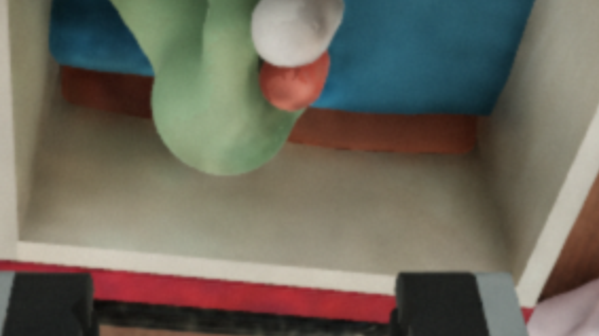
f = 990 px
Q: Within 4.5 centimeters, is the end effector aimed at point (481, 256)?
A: No
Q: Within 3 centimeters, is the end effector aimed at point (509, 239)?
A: No
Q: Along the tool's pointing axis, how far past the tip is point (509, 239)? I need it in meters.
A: ~0.054 meters
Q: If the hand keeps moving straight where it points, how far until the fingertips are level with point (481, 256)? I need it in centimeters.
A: ~5.0 centimeters
